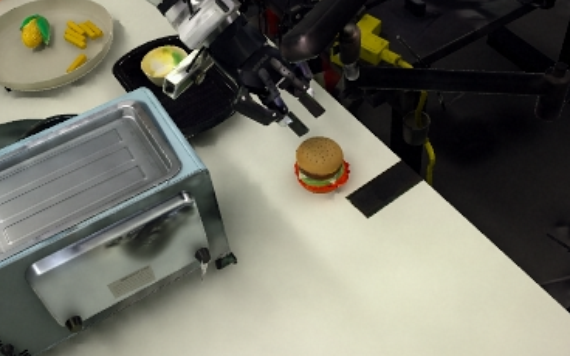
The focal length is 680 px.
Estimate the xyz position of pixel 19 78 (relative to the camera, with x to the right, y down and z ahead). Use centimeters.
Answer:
(-47.4, -17.8, 122.5)

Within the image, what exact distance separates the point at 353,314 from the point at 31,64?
2.533 feet

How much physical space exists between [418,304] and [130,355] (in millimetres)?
372

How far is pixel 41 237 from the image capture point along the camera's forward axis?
0.725m

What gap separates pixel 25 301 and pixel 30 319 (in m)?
0.036

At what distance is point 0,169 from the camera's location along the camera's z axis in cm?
80.9

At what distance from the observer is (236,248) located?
3.106ft

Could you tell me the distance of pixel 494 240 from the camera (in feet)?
5.968

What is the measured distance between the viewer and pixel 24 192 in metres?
0.787

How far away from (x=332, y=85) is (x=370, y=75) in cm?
60.5

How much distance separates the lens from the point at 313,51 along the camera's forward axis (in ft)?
2.223

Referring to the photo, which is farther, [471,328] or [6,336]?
[471,328]

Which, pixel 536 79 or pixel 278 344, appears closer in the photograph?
pixel 536 79

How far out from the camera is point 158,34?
1278 mm

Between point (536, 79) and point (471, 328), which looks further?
point (471, 328)

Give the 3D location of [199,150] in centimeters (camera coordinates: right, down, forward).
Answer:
(-13.6, -4.3, 107.5)

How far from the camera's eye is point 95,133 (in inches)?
33.02

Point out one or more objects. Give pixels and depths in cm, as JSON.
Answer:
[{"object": "toy corn", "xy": [33, 34], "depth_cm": 124.8}, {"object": "toy hamburger", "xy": [315, 172], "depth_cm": 96.5}, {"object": "power strip", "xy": [374, 50], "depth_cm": 110.1}, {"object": "beige plate", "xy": [41, 67], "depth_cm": 124.0}, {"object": "metal baking tray", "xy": [16, 198], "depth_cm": 78.1}, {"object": "light blue toaster oven", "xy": [44, 313], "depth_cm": 79.2}]
